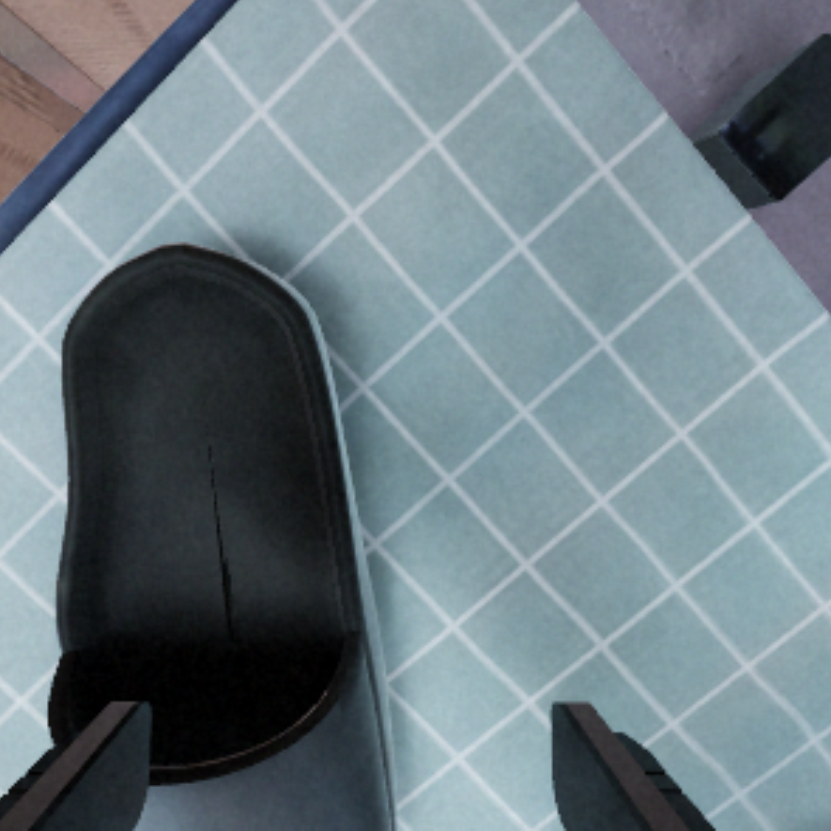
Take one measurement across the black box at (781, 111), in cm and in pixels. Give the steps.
Physical span ≈ 18.4 cm
Endpoints: (752, 77), (824, 160)
Span in pixels = sqrt((824 - 752)^2 + (160 - 77)^2) = 110 px
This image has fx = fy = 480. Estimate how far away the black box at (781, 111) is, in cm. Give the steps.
Depth = focal length * physical span / span in pixels = 480 * 18.4 / 110 = 80.3 cm
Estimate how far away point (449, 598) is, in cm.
19.2
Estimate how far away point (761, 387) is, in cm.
18.0
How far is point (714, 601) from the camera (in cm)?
19.2
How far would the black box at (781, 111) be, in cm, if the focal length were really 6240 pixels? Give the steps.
Depth = focal length * physical span / span in pixels = 6240 * 18.4 / 110 = 1043.8 cm
